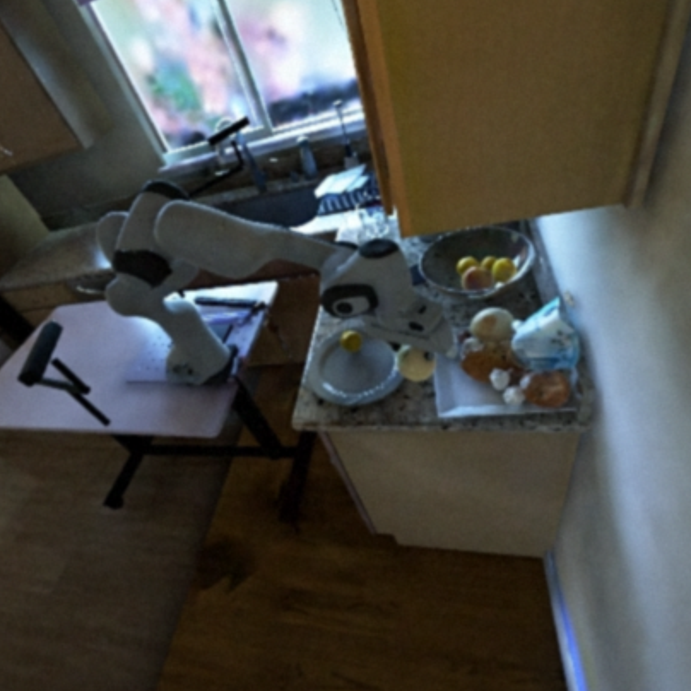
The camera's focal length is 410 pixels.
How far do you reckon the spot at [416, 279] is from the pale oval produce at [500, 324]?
1.3 feet
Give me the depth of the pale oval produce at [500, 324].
3.3 feet
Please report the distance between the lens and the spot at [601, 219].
2.4 feet
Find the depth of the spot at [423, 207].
2.0 feet
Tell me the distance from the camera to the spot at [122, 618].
5.6 feet
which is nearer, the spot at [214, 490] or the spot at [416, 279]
The spot at [416, 279]
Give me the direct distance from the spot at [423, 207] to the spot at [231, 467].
6.0 feet
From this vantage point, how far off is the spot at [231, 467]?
6.9 feet
